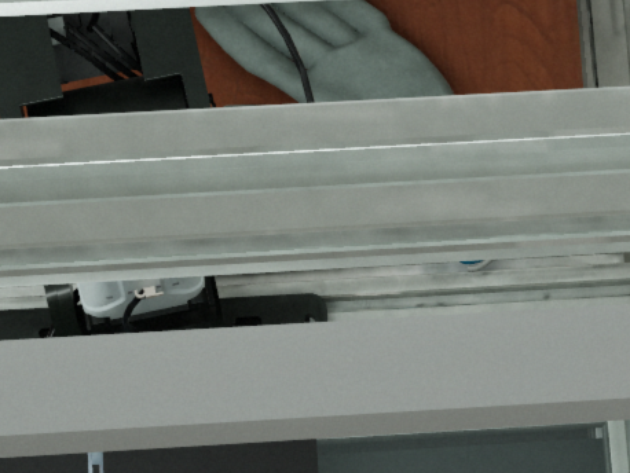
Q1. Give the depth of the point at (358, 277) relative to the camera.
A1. 1.672 m

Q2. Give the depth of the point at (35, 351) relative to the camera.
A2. 0.655 m

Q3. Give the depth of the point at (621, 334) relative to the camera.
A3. 0.657 m

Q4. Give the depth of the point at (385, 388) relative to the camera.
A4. 0.653 m

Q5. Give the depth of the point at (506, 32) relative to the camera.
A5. 1.695 m

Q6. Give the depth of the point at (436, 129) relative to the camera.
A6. 0.623 m

